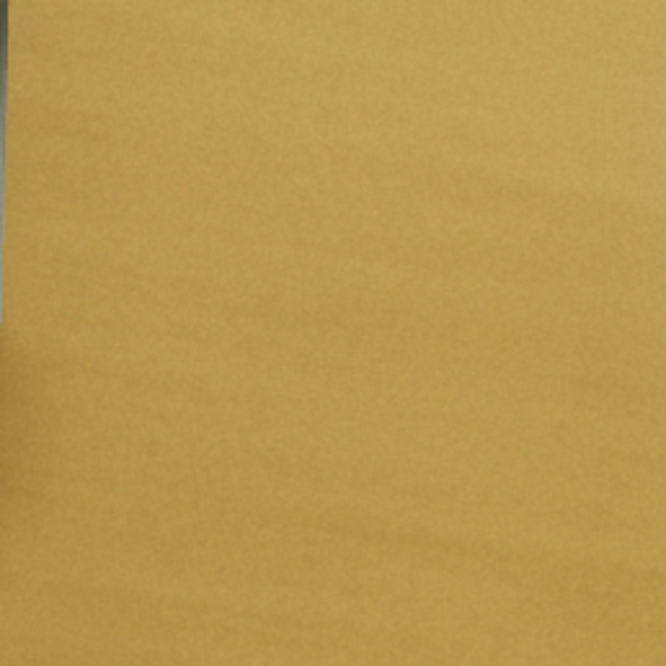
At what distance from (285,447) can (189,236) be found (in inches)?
1.06

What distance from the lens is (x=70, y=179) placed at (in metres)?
0.289

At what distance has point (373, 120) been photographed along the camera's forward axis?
11.66 inches

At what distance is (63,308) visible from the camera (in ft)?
0.928

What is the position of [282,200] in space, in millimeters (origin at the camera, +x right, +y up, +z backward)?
(-6, 15, -291)

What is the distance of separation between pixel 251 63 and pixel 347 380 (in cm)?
4.0

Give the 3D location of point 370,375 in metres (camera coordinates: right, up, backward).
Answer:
(0.004, -0.005, -0.284)

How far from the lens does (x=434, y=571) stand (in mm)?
276

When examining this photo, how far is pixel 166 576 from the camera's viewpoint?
27.2 centimetres

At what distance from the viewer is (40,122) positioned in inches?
11.47

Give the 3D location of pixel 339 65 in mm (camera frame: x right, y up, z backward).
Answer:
(1, 31, -298)

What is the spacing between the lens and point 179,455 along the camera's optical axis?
0.911 ft

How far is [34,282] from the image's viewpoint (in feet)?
0.931

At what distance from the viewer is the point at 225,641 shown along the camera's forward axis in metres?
0.270
